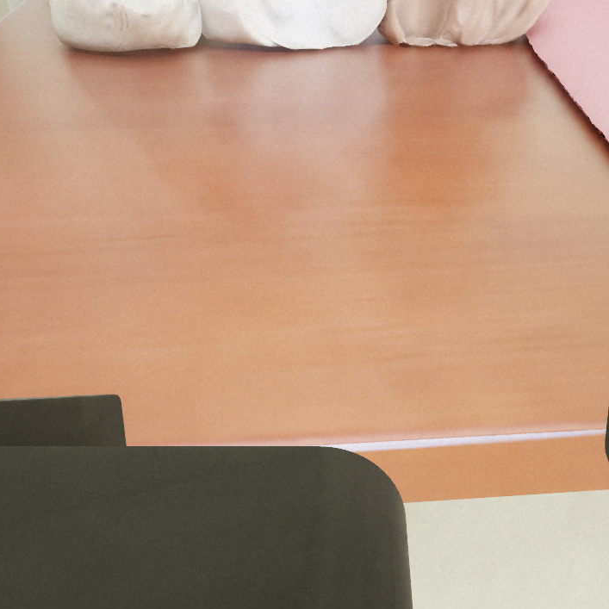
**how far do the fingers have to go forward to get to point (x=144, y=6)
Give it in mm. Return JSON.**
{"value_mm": 373}

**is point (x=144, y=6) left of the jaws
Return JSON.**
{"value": true}

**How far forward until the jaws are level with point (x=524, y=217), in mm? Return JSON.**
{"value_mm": 196}

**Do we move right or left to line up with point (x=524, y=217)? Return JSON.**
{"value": "right"}

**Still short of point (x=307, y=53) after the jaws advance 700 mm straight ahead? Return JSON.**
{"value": false}

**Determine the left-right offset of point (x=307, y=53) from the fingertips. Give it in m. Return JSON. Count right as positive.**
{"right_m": -0.045}

